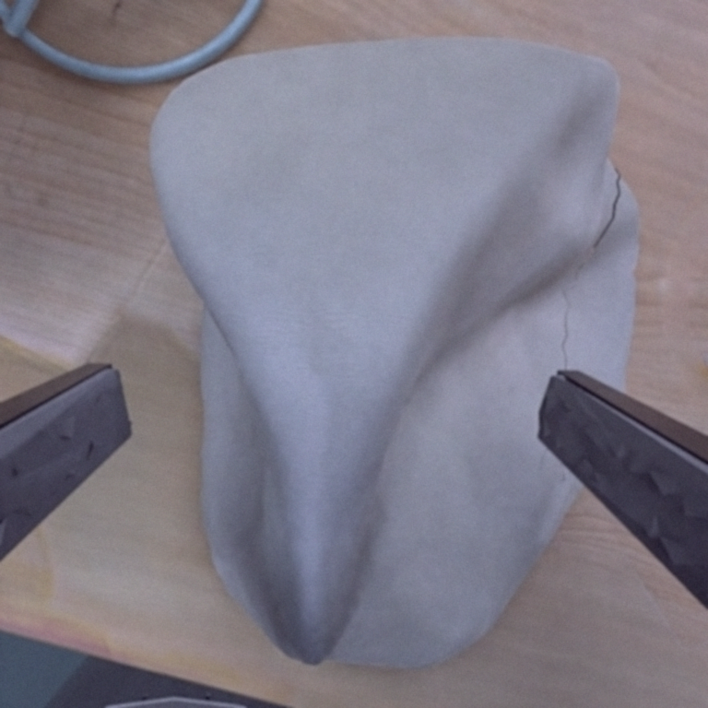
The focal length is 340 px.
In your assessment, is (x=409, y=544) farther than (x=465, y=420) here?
No

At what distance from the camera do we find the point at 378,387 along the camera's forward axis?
0.053m

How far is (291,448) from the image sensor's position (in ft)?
0.173

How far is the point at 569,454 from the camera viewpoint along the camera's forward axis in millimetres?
63

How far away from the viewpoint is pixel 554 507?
147 mm

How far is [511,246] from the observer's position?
83 mm

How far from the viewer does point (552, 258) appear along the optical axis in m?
0.098

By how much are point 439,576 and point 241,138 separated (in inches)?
5.75

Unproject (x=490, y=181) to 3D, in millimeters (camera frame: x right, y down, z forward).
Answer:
(25, -31, 61)

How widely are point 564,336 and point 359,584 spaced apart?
0.378 feet

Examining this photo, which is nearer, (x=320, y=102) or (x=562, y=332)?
(x=320, y=102)

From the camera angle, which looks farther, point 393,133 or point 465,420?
point 465,420

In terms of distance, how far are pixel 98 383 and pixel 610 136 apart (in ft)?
0.465

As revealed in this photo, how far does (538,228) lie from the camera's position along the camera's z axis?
87 millimetres

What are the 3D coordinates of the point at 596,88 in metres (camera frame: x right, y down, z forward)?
(0.061, -0.067, 0.086)

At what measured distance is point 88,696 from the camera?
385mm
